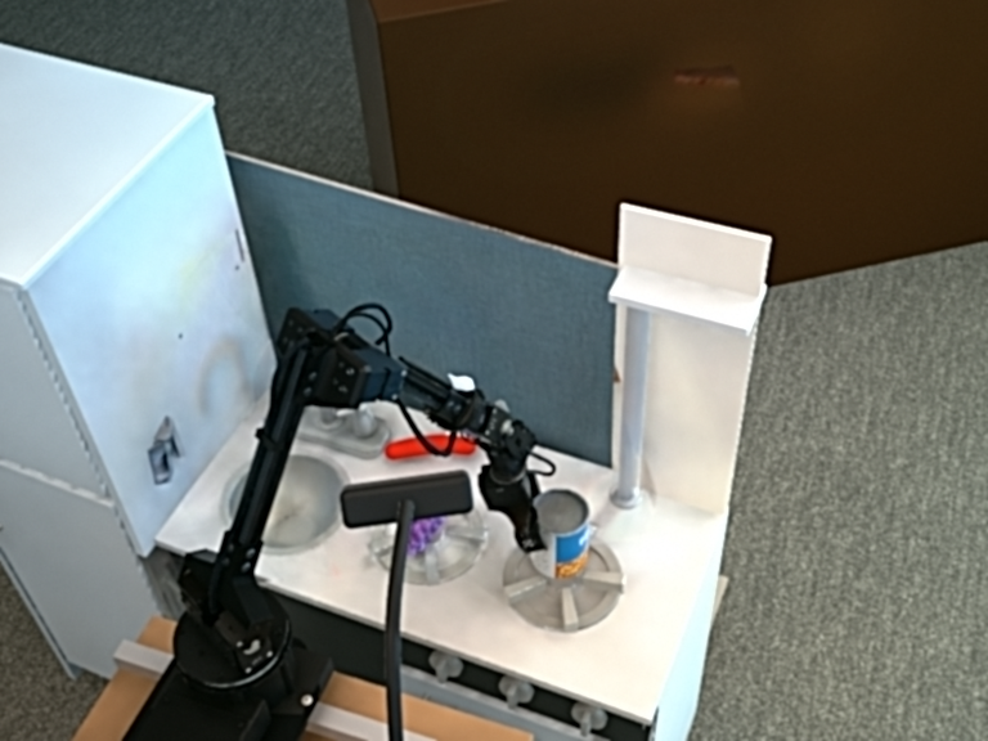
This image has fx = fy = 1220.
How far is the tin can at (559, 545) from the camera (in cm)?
134.1
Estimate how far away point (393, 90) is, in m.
1.855
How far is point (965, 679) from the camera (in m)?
1.804
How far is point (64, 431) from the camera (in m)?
1.282
